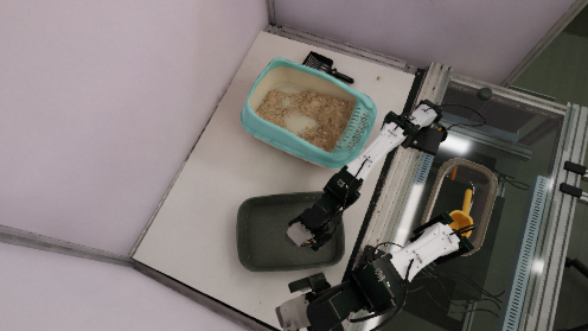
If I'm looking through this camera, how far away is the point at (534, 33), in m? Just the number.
1.14
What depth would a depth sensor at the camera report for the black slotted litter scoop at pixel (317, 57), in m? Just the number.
1.42
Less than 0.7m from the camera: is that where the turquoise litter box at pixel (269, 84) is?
No
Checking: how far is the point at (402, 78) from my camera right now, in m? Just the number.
1.38
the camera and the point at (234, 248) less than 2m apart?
Yes
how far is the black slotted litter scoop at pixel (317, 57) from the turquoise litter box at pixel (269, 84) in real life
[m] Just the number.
0.25
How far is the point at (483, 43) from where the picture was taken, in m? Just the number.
1.24
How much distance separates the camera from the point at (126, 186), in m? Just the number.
1.00
